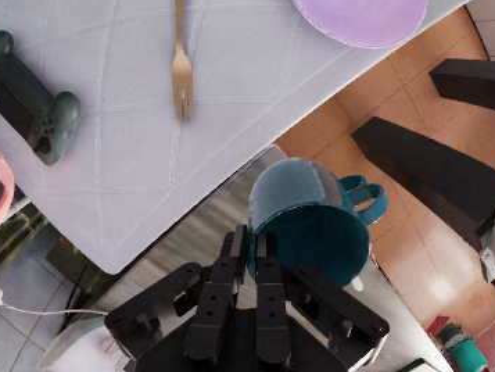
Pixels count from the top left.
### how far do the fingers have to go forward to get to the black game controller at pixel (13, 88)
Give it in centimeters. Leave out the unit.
11.1

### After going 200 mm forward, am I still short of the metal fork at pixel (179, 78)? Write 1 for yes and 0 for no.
0

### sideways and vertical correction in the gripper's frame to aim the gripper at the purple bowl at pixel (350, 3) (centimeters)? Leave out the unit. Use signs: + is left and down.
[-10.4, -19.7]

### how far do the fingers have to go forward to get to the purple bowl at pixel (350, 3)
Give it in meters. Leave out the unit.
0.168

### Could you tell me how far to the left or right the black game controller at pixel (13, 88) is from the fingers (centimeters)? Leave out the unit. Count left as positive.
32.5

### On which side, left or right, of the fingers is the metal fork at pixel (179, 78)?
left

